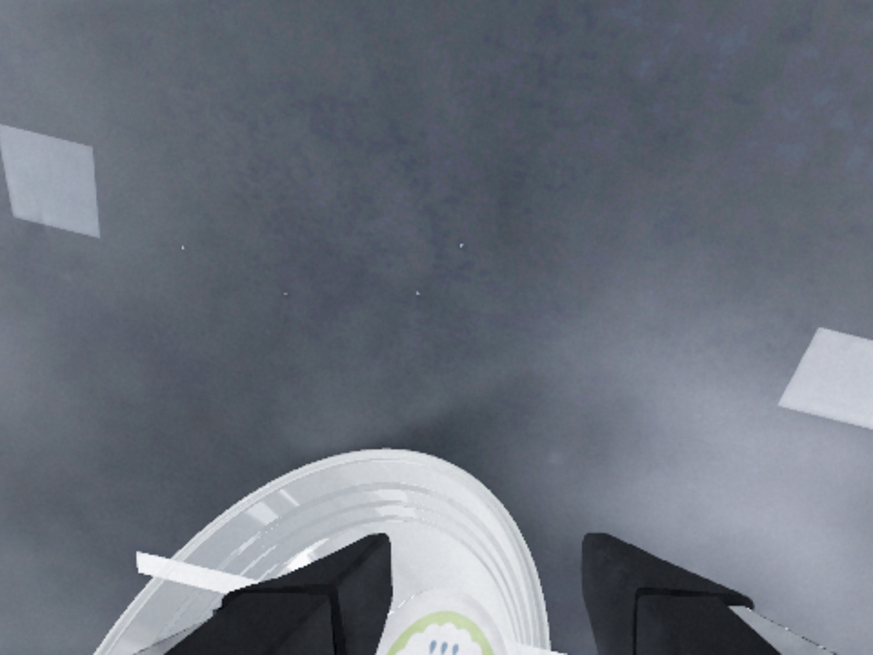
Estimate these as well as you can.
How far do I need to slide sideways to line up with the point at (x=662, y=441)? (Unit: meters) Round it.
0.04 meters to the right
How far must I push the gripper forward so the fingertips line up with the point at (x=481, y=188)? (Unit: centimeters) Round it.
2 centimeters
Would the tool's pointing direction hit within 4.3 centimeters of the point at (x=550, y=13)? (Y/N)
N
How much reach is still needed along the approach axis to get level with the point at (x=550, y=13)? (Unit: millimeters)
8 millimeters
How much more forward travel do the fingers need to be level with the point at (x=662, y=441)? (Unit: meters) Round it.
0.03 meters
